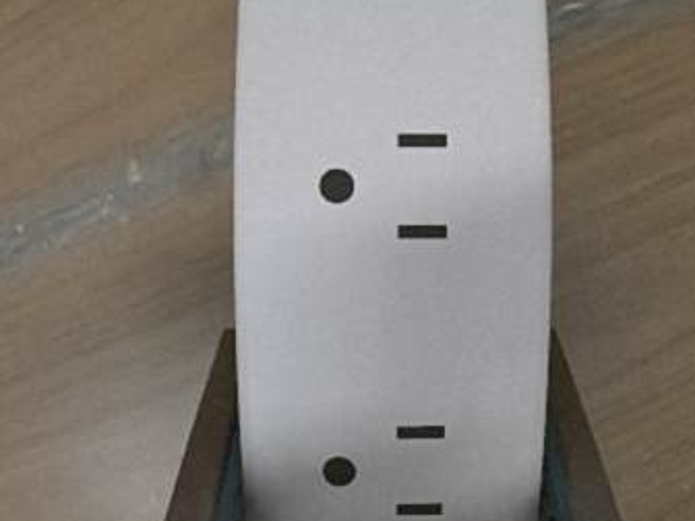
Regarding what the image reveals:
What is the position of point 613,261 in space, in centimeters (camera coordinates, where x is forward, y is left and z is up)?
(18.3, -8.1, -0.1)

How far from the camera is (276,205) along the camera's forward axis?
8.9 cm

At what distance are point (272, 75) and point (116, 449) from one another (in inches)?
6.12

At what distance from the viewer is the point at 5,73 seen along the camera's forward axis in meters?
0.188

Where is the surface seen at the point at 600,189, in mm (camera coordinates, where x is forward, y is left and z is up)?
(181, -77, 21)

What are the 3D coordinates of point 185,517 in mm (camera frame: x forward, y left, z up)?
(85, 24, -38)

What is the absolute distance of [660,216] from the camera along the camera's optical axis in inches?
7.11

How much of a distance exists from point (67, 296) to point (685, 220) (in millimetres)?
199

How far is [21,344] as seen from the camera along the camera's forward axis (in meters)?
0.195

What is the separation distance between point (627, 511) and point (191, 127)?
0.189 meters

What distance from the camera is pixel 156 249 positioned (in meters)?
0.190

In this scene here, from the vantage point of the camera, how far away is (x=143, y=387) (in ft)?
0.635

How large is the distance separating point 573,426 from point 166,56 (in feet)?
0.513

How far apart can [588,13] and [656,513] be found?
16.8 centimetres

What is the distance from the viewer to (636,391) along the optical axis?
18.6 cm

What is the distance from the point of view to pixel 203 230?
0.618 feet

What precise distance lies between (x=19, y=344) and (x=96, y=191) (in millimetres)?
60

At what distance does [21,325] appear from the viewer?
0.638 ft
